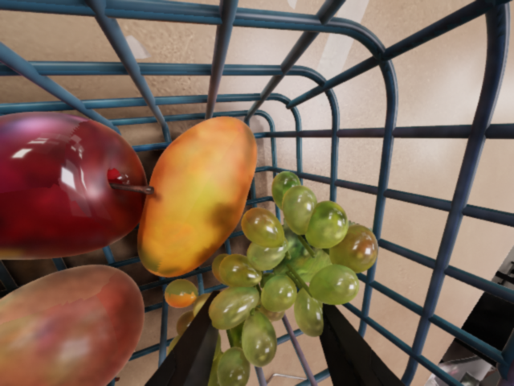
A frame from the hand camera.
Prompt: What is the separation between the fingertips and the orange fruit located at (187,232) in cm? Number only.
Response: 5.8

